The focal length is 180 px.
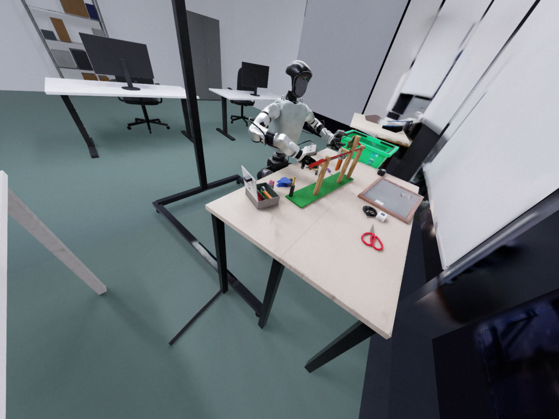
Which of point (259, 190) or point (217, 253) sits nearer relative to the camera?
point (259, 190)

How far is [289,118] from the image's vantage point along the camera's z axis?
98.7 centimetres

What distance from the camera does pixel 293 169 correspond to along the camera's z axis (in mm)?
1125

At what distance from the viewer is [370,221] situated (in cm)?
83.1

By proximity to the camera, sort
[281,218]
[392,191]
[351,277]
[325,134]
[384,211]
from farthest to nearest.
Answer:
[325,134] > [392,191] > [384,211] > [281,218] > [351,277]

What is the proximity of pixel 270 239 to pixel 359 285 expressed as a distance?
333 millimetres

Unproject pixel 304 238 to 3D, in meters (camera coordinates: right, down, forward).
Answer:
(0.096, 0.115, 0.682)

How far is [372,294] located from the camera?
21.62 inches

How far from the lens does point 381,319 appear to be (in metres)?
0.496

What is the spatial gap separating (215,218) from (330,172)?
2.533ft

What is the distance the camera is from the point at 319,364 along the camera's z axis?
857 mm

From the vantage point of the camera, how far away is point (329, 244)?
681 mm

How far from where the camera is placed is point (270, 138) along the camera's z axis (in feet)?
2.695

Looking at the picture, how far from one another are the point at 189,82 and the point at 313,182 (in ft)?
3.976

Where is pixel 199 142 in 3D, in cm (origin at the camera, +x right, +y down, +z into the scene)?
(-73.3, -61.6, 161.4)

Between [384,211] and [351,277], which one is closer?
[351,277]

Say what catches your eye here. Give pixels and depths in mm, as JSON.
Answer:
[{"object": "grey board", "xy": [389, 194], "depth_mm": 1050}, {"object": "case", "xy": [259, 201], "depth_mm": 739}]

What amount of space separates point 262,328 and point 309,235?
80.6 centimetres
